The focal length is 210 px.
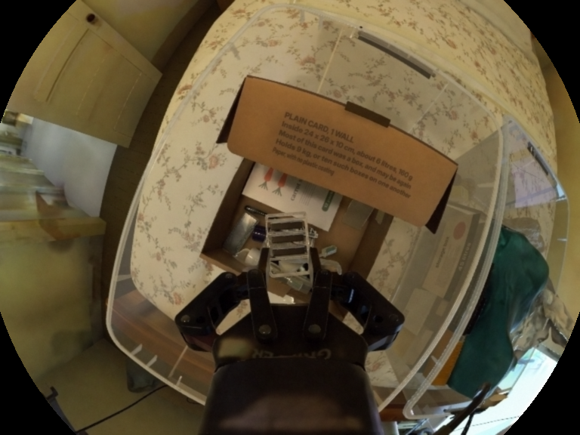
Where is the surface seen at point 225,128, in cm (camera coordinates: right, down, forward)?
(-8.2, -11.3, 24.3)

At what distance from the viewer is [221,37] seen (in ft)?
1.374

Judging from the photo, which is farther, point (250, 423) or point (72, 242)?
point (72, 242)

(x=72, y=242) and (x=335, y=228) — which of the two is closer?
(x=335, y=228)

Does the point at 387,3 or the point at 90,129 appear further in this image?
the point at 90,129

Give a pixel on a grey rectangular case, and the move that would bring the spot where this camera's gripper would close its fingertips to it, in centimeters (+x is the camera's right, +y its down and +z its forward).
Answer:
(242, 230), offset (-9.9, -0.9, 22.8)

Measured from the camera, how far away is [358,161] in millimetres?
217

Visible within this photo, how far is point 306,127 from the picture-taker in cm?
21.2

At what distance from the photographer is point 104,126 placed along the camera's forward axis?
0.942 meters

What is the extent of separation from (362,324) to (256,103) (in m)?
0.235

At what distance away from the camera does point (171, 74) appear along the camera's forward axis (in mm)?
1221

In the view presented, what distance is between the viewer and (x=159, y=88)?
1.230m

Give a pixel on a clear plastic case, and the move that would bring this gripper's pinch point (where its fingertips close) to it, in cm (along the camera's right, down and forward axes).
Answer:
[294,237], offset (0.5, -1.7, 0.0)

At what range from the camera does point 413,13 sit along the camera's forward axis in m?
0.394

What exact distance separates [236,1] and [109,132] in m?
1.237

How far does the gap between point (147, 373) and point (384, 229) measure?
1.344m

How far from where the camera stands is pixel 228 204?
389 millimetres

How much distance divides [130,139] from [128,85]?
1.414 feet

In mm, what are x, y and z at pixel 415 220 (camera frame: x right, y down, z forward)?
(159, 4, 233)
